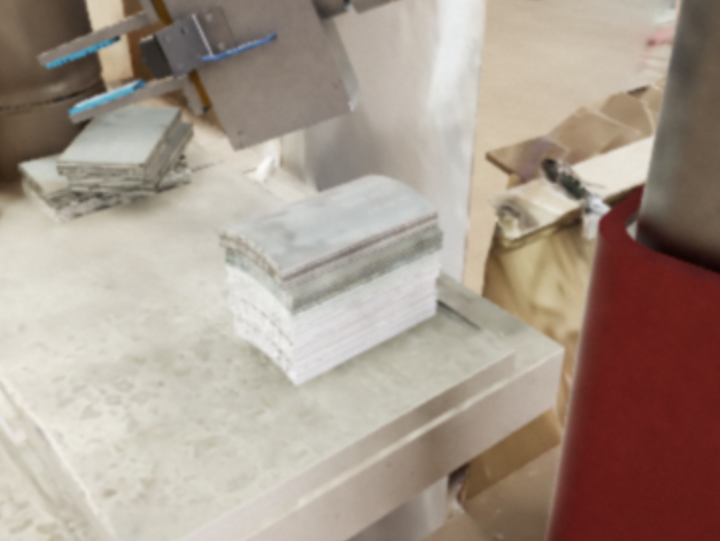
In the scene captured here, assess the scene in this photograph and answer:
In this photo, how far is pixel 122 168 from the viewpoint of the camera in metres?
0.643

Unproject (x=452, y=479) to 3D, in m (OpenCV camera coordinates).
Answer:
(0.143, 0.321, 1.302)

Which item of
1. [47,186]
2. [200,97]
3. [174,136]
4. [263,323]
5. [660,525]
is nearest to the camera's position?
[660,525]

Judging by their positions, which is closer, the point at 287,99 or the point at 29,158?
the point at 287,99

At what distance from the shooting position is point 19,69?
682 mm

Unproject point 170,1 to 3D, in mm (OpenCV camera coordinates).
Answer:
(-111, -158, 505)

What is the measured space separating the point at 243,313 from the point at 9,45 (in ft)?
1.053

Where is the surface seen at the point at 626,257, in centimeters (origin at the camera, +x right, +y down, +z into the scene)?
(7.3, -0.4, 22.9)

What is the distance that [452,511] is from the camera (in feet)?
4.094

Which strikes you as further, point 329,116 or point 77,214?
point 77,214

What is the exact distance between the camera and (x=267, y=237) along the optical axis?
0.473 metres

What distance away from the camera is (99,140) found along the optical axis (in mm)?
677

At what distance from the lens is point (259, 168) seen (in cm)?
77.7

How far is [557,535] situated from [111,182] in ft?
1.524

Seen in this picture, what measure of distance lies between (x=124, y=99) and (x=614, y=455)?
0.401m

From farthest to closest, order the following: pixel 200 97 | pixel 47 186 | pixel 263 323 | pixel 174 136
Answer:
1. pixel 174 136
2. pixel 47 186
3. pixel 200 97
4. pixel 263 323

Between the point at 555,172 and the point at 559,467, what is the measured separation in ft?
3.074

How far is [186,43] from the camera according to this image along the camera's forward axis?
49.9cm

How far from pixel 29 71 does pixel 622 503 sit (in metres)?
0.590

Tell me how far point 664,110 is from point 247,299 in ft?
1.085

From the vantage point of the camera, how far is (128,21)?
1.717ft

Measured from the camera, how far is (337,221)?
0.490 m

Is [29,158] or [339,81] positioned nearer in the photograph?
[339,81]
